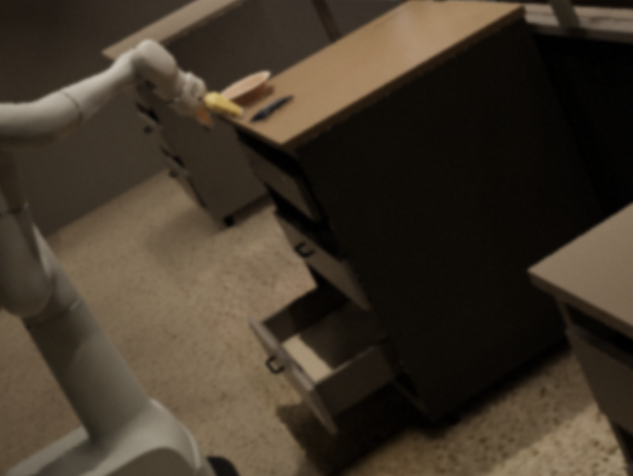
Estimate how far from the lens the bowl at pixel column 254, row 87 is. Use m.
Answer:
2.86 m
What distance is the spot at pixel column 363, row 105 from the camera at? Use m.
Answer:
2.47 m
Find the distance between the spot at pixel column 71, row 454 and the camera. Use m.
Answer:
2.84 m
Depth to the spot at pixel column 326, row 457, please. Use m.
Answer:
2.92 m
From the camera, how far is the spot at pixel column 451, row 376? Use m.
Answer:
2.70 m
